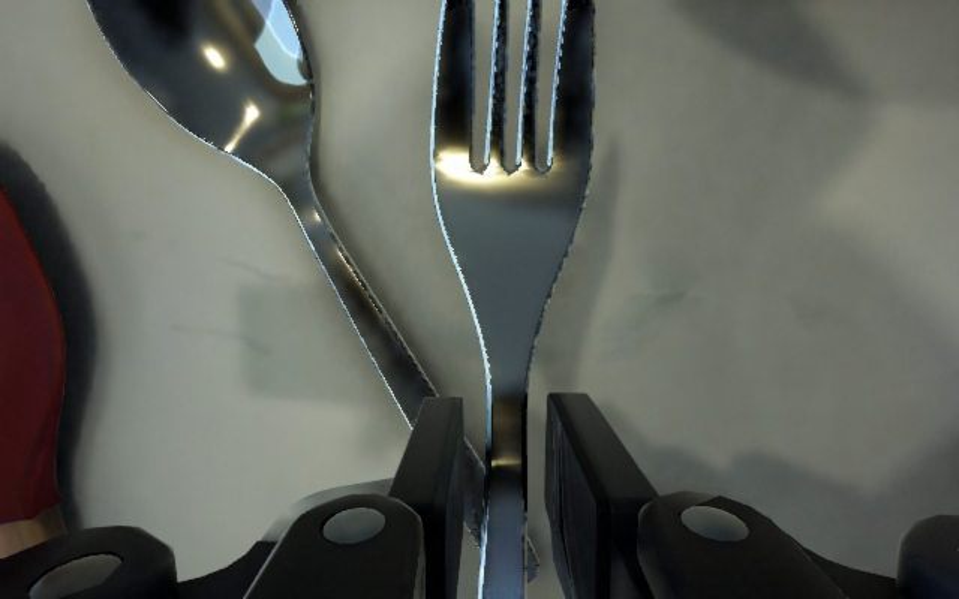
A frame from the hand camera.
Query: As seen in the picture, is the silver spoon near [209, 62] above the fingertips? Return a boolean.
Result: true
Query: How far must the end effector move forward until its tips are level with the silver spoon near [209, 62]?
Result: approx. 3.9 centimetres
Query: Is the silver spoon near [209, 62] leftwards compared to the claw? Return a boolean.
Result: true
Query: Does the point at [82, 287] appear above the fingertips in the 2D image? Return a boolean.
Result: true
